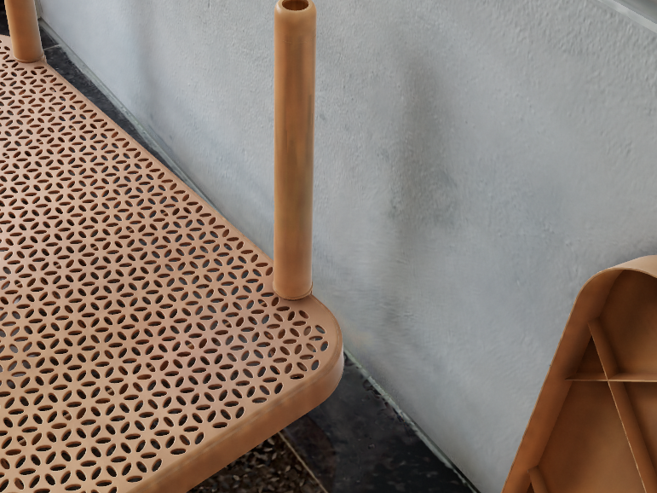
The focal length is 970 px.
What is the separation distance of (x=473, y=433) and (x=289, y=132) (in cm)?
36.4

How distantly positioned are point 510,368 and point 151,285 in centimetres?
39.8

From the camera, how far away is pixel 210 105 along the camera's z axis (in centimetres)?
123.5

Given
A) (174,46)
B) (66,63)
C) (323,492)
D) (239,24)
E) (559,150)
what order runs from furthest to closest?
(66,63) > (174,46) > (239,24) > (323,492) > (559,150)

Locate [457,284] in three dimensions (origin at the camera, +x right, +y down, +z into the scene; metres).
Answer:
(0.121, 0.036, 0.915)

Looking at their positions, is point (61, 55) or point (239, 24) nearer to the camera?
point (239, 24)

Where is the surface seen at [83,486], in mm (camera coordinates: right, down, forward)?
(-219, 214, 858)

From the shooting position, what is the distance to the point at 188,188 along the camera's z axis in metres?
1.17

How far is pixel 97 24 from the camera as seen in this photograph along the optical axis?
1483 mm

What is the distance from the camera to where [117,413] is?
919 millimetres

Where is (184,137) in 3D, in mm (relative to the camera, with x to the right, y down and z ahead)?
(-203, -153, 1354)

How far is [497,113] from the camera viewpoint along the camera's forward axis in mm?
774

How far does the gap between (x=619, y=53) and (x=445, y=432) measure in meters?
0.52

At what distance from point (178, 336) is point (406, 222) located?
0.864 ft

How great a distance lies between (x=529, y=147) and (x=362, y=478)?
441 mm

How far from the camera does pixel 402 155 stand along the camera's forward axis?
2.986 feet

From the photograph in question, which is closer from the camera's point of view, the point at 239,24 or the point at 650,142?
the point at 650,142

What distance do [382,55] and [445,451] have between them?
1.452 ft

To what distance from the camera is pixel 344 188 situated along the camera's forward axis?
102.6 cm

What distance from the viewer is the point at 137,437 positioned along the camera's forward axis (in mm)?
1058

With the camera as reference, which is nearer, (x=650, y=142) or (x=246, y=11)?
(x=650, y=142)

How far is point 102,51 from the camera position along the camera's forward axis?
4.954ft

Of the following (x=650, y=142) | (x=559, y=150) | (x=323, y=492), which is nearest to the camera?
(x=650, y=142)
